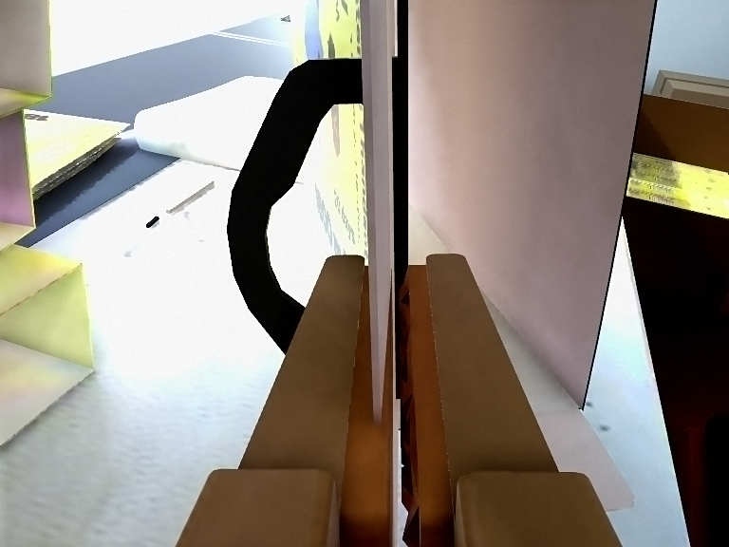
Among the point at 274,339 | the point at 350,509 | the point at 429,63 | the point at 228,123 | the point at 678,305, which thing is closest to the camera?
the point at 350,509

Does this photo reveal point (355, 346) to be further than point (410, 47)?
No

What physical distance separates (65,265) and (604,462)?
17.1 centimetres

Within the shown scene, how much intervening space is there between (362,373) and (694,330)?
0.841 m

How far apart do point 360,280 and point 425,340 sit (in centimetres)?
1.2

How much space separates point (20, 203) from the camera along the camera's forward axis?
207mm

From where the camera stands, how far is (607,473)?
11.1 cm

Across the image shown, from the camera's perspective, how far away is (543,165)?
14.3 cm

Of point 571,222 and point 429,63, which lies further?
point 429,63

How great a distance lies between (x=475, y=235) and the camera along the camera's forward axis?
0.626 feet

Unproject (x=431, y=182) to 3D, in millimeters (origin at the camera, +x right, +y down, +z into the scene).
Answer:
(27, -36, 231)

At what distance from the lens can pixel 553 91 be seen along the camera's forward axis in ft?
0.438

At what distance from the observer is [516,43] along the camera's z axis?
0.149m

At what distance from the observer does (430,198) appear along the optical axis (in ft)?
0.767

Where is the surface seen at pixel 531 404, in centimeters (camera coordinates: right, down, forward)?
(3.9, 3.0, 13.5)

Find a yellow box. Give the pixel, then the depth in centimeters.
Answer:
[707, 173], 103.3 centimeters

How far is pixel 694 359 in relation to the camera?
0.783 meters

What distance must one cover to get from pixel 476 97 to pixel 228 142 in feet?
0.768
